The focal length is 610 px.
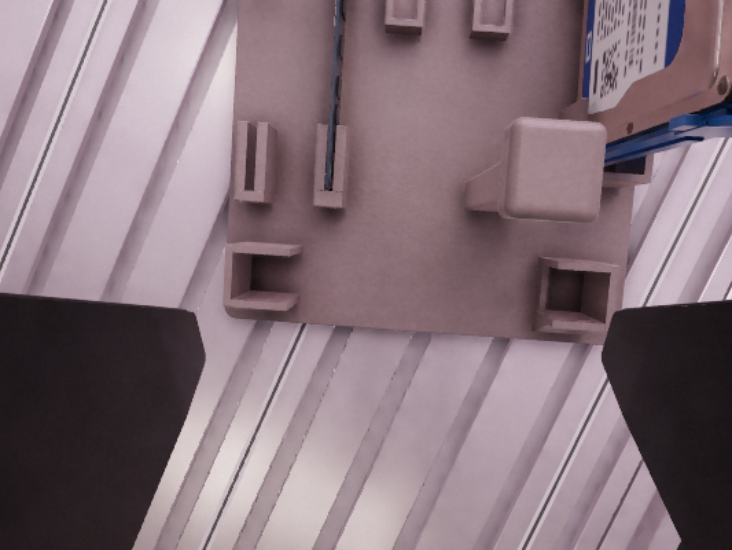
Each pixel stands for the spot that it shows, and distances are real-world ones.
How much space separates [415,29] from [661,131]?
13.8 cm

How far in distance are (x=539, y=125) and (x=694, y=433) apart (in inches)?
4.49

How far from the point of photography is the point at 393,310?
31.8 centimetres

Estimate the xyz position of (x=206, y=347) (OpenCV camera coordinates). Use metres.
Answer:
(-0.086, 0.039, 0.330)

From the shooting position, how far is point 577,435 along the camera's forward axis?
1.062 feet

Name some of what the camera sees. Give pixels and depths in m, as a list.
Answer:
- memory module (338,15): 0.277 m

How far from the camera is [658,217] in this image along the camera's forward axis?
0.312m

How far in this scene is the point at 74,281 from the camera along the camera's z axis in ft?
1.084

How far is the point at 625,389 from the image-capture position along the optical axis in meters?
0.099

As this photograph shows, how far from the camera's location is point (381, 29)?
306 millimetres

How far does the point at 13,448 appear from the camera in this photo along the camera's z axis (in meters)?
0.059

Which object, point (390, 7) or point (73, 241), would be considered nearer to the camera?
point (390, 7)

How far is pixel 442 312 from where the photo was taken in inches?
12.46

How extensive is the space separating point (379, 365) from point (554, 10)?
203 mm

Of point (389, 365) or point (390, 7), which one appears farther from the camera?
point (389, 365)

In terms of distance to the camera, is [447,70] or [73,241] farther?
[73,241]

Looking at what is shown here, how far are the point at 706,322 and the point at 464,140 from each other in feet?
0.806

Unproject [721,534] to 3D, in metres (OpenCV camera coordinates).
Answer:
(0.044, 0.032, 0.073)
